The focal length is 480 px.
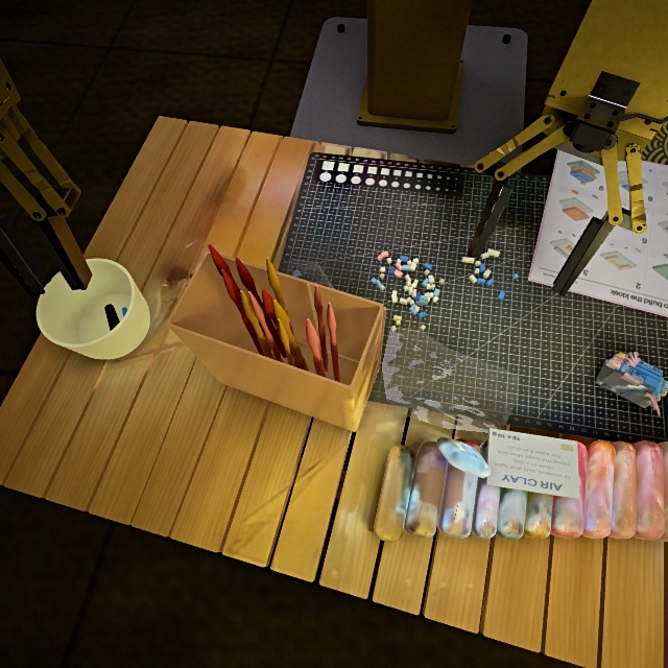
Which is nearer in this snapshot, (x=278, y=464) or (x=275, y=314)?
(x=275, y=314)

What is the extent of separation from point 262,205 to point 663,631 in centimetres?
55.5

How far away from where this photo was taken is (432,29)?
759 mm

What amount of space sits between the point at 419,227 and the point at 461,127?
1.641 ft

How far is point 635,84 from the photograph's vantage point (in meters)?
0.334

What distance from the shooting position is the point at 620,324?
1.562ft

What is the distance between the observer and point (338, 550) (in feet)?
1.362

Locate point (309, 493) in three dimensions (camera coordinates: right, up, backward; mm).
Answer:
(-22, -145, -436)

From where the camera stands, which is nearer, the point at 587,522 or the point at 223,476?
the point at 587,522

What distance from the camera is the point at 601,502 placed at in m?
0.384

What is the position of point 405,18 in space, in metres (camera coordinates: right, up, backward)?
(0.113, 0.497, -0.751)

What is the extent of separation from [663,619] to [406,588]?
0.203 m

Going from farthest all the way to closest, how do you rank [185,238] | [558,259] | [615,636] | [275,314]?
[185,238] > [558,259] > [615,636] > [275,314]

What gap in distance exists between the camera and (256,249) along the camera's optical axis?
1.785ft

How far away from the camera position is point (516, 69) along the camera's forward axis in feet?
3.205

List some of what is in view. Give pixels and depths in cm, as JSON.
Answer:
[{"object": "pink modelling tools", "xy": [320, 370], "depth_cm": 37.5}, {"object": "white cup", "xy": [113, 282], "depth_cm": 50.5}, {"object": "empty clear bag", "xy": [443, 388], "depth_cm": 44.5}]

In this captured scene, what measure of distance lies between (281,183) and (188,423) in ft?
0.996

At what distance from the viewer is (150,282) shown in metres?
0.535
